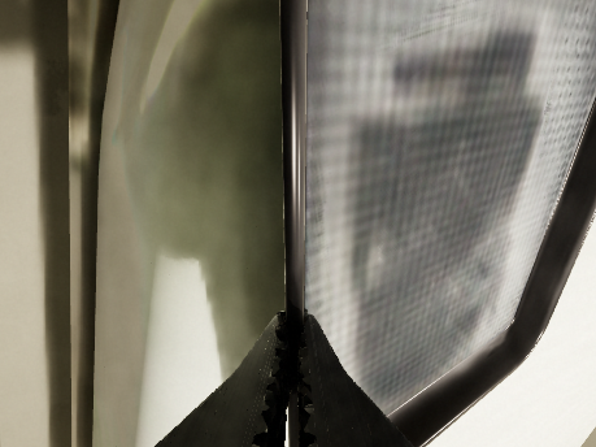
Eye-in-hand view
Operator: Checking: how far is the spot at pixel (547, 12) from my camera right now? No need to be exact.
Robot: 12 centimetres
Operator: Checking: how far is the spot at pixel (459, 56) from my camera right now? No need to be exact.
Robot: 10 centimetres
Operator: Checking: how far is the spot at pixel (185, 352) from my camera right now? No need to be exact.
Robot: 15 centimetres
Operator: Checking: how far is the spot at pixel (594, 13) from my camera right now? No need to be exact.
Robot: 14 centimetres
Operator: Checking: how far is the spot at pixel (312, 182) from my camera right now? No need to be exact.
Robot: 9 centimetres
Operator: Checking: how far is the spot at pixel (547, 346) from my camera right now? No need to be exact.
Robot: 43 centimetres
